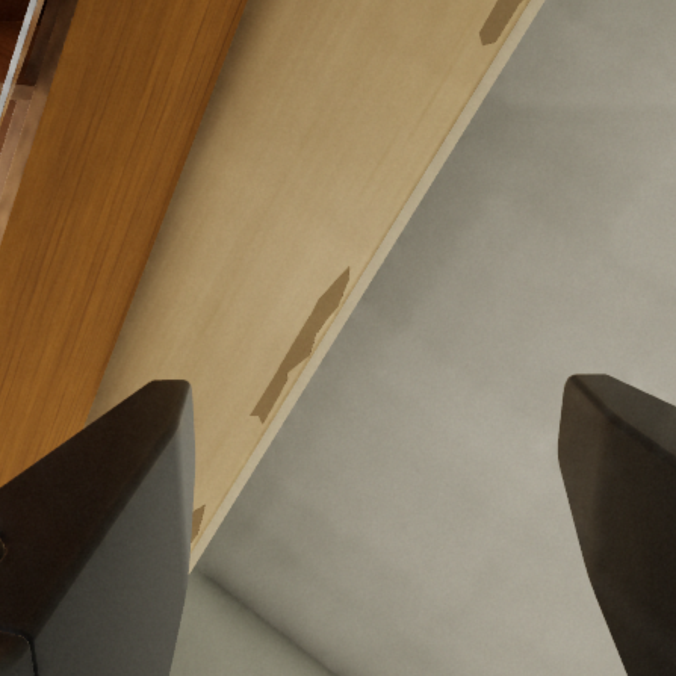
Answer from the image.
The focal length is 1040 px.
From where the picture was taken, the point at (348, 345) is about 359 mm away.
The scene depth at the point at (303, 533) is 386 mm.
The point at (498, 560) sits 361 mm from the camera.
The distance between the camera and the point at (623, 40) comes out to 302 mm.
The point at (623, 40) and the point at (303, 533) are 203 mm apart.
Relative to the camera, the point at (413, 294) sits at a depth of 345 mm.
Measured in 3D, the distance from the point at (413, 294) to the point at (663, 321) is 79 mm.
